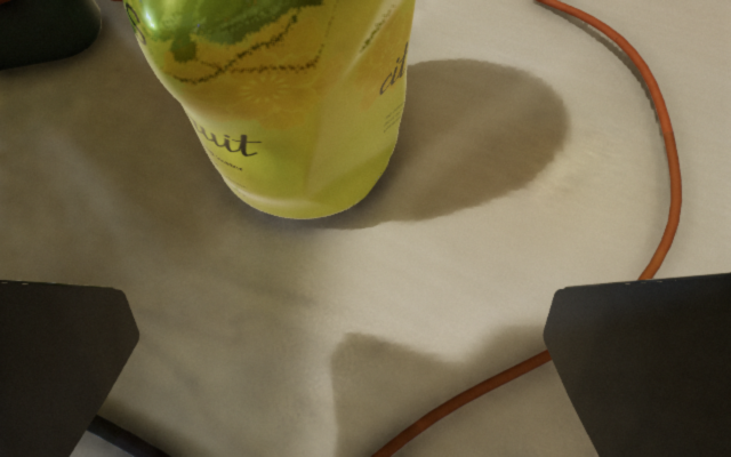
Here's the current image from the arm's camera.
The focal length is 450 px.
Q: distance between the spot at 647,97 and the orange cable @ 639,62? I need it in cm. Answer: 1.5
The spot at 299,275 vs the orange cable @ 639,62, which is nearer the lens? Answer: spot at 299,275
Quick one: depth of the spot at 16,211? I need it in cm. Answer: 16.3
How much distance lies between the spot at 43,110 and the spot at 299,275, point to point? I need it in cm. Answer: 13.2
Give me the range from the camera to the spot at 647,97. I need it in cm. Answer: 18.7
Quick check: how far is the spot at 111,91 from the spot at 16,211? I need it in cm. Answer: 6.1
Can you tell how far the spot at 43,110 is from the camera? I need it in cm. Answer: 18.6
